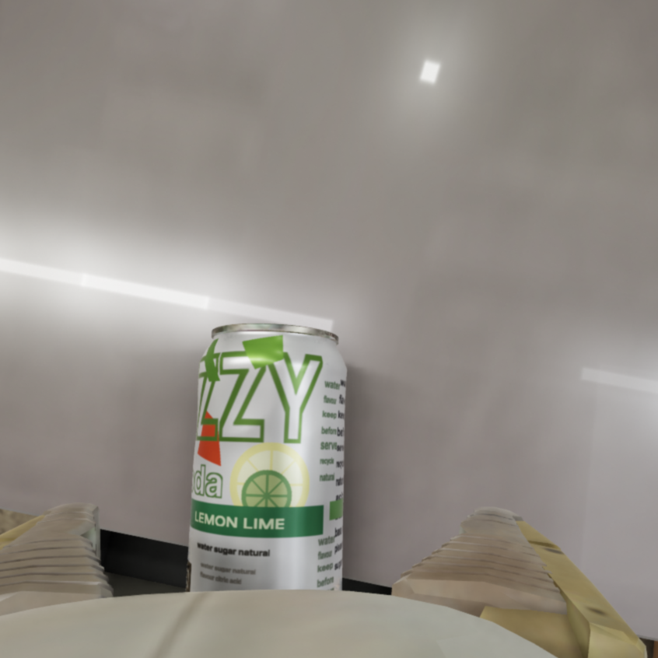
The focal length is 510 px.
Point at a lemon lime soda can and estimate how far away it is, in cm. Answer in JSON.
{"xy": [237, 501], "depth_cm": 18.4}
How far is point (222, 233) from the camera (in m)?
0.260
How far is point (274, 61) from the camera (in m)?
0.271
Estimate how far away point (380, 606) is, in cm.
4.1
